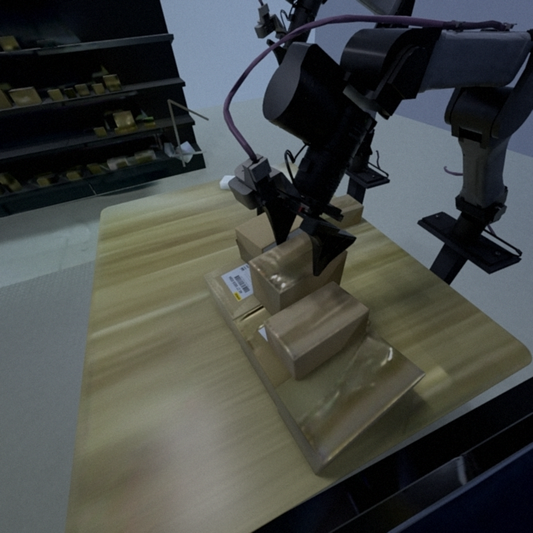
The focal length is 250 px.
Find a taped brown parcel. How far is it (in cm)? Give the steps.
Pixel: (367, 362)
Edges: (292, 435), (392, 345)
Apparent size = √((392 - 292)² + (435 - 345)²) = 135 px
True size ≈ 19.3 cm
Depth = focal length · true size / apparent size = 250 · 19.3 / 135 = 35.7 cm
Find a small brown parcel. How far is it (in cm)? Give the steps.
Pixel: (319, 330)
Edges: (276, 353), (355, 297)
Apparent size = √((355 - 276)² + (353 - 297)²) = 97 px
True size ≈ 14.3 cm
Depth = focal length · true size / apparent size = 250 · 14.3 / 97 = 36.9 cm
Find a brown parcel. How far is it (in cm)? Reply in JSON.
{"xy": [227, 297], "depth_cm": 46.4}
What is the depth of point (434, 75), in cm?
27.8
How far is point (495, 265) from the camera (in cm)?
59.2
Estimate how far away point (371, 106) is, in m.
0.280
